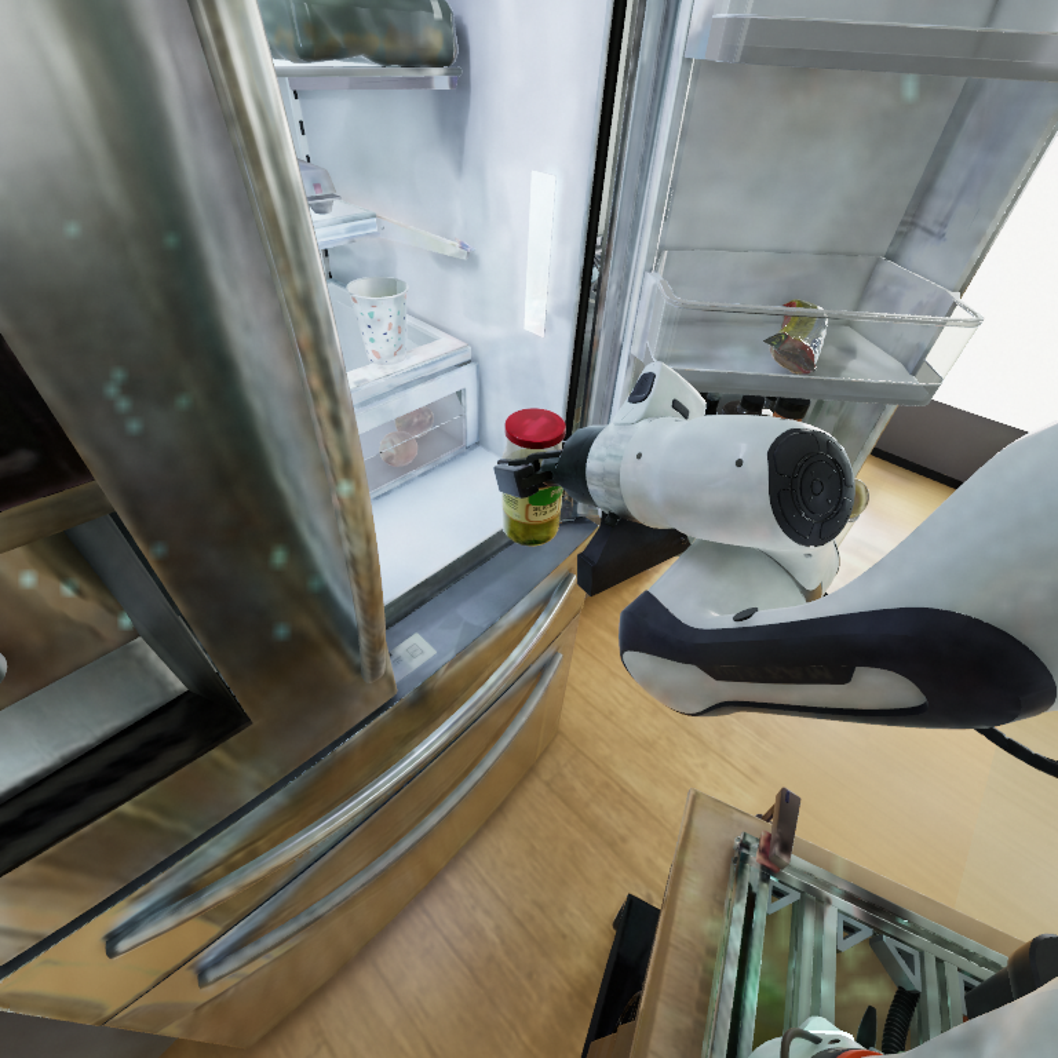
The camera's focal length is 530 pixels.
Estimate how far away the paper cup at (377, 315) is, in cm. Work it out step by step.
Real size ≈ 13.3 cm
Opposite edges: (377, 277), (377, 365)
Size in the image = 365 - 277 = 88 px
Depth = focal length · real size / size in the image = 530 · 13.3 / 88 = 80.1 cm
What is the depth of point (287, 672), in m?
0.512
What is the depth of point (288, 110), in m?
0.917
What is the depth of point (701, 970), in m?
0.605
